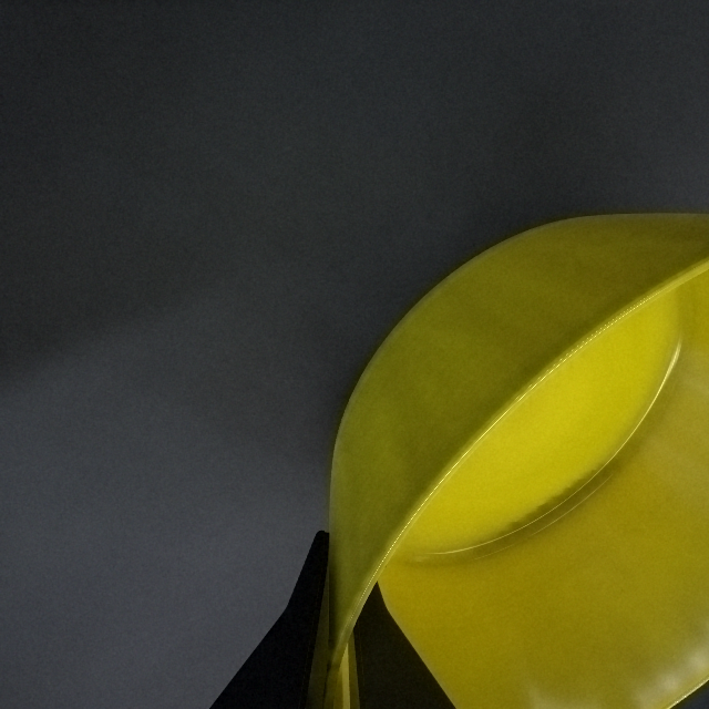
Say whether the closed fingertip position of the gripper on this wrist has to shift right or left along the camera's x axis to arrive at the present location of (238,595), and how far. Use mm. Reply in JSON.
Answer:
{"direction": "left", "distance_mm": 38}

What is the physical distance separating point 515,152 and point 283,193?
6.9 cm

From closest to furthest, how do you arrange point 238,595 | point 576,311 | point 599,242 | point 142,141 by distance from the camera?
1. point 576,311
2. point 599,242
3. point 142,141
4. point 238,595

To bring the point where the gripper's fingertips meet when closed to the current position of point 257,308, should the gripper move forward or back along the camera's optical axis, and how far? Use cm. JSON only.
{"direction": "forward", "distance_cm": 3.0}

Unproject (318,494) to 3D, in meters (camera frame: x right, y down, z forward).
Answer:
(-0.012, 0.048, 0.251)

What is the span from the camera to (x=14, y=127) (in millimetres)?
157

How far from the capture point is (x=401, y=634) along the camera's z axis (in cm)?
13.7

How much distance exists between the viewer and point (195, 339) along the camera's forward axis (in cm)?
20.1

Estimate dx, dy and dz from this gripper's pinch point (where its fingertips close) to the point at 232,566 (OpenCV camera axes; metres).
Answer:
(-0.039, 0.027, 0.080)

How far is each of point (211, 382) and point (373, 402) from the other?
0.068 meters

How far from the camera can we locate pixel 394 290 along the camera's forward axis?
8.57 inches

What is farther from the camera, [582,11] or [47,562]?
[47,562]

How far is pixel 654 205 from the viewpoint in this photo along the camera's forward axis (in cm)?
23.9

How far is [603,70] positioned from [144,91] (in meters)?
0.125

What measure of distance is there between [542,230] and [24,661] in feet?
0.693

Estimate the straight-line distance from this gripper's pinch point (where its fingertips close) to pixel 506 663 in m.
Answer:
0.091

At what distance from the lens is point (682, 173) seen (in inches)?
9.29

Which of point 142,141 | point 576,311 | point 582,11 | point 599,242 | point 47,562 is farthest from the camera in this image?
point 47,562

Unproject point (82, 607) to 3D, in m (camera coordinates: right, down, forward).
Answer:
(-0.088, 0.082, 0.237)

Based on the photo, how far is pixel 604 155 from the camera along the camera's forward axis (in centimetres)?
22.0

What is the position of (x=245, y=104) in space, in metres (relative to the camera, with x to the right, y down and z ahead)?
(-0.026, -0.059, 0.173)

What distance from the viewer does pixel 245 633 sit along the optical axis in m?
0.275

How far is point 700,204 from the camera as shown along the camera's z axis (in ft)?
0.808

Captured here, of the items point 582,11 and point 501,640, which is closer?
point 582,11

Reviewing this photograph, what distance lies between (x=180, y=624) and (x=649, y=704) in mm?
157

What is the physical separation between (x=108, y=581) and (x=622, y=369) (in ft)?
0.578

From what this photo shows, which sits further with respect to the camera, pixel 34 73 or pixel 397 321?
pixel 397 321
